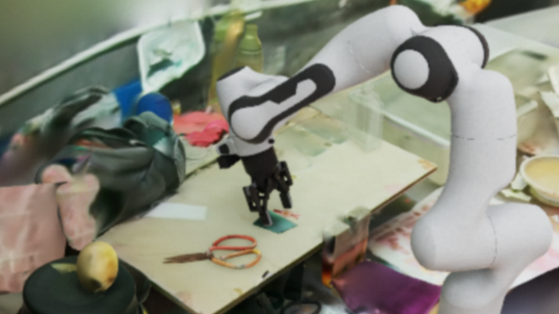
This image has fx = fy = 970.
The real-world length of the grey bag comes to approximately 1.0 feet.
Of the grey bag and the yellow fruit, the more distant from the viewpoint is the grey bag.
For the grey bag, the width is 0.7 feet.
